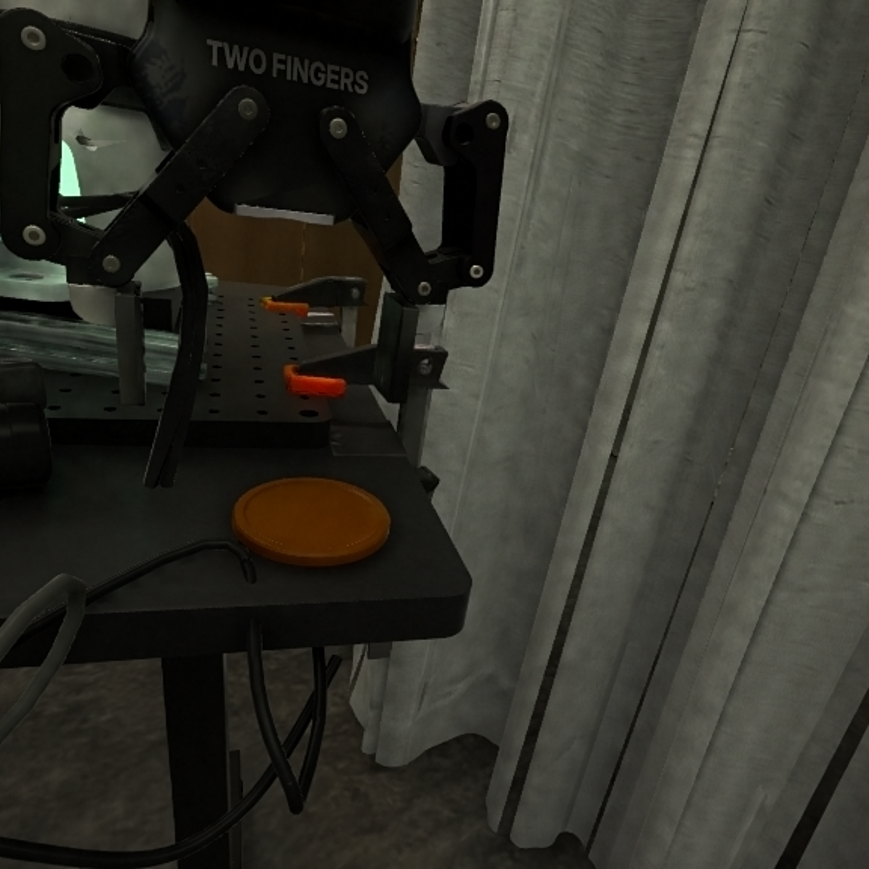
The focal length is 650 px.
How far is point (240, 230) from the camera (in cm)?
179.7
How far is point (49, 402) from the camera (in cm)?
33.3
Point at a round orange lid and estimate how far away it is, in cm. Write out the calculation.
Pixel: (335, 525)
Endpoints: (232, 522), (390, 522)
Size in pixels = 390 - 232 = 158 px
Actual size ≈ 6.7 cm
Depth = focal length * actual size / size in pixels = 650 * 6.7 / 158 = 27.6 cm
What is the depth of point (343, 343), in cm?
58.2
